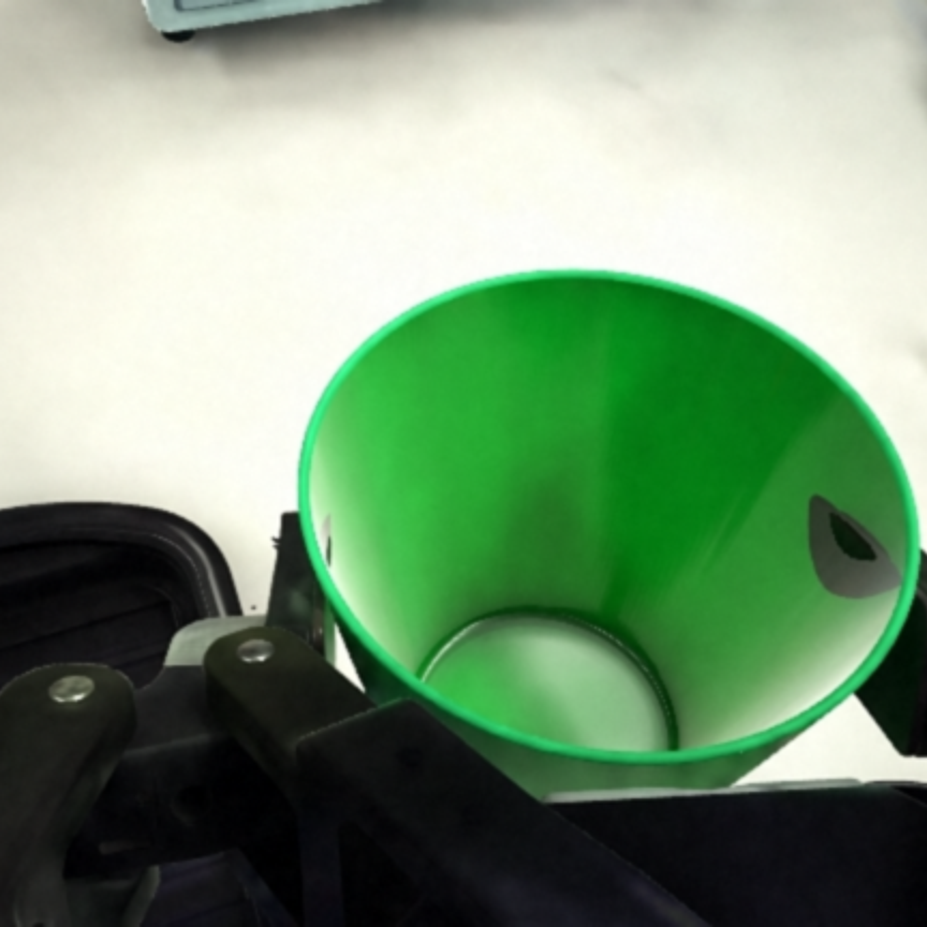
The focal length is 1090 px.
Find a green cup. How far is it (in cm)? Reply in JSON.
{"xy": [612, 616], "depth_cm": 20.7}
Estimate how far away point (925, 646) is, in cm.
12.8
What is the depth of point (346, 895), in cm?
9.6
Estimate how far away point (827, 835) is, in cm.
9.1
